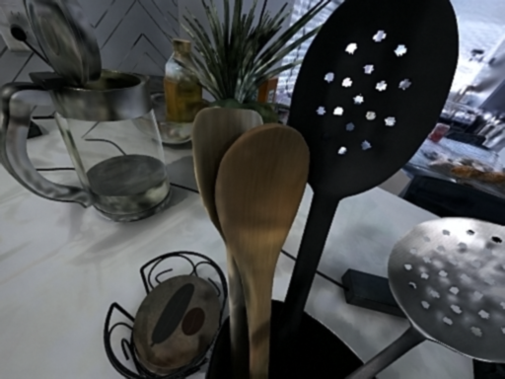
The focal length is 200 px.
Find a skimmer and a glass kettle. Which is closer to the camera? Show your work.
Skimmer: at (420, 326), depth ≈ 12.7 cm
Glass kettle: at (100, 121), depth ≈ 27.2 cm
Compare the depths: 12.7 < 27.2
Answer: skimmer
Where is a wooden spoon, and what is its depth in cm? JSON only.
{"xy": [256, 190], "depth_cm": 11.6}
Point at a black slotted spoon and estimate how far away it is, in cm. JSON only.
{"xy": [433, 57], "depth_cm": 9.2}
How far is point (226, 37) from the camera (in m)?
0.411
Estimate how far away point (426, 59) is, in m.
0.093
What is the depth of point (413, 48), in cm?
9.5
